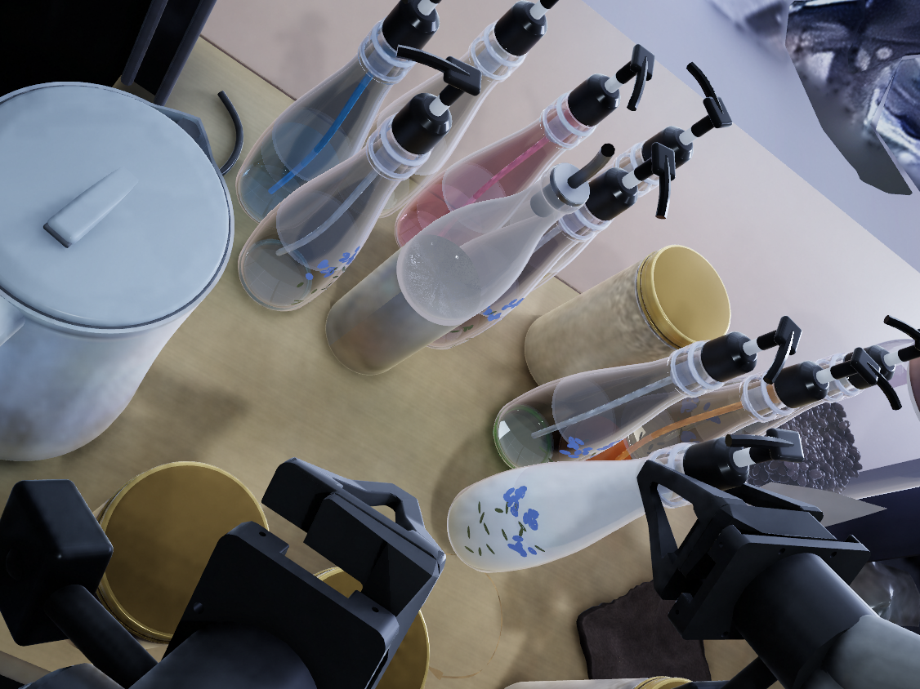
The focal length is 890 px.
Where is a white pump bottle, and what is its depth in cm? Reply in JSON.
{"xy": [499, 526], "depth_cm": 62.2}
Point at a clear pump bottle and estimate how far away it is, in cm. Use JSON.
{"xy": [558, 426], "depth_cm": 70.3}
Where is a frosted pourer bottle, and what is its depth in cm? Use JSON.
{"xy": [375, 326], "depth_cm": 66.7}
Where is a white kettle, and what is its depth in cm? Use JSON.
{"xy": [63, 276], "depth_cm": 39.0}
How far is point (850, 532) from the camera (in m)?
0.94
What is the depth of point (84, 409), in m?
0.51
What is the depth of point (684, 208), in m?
1.04
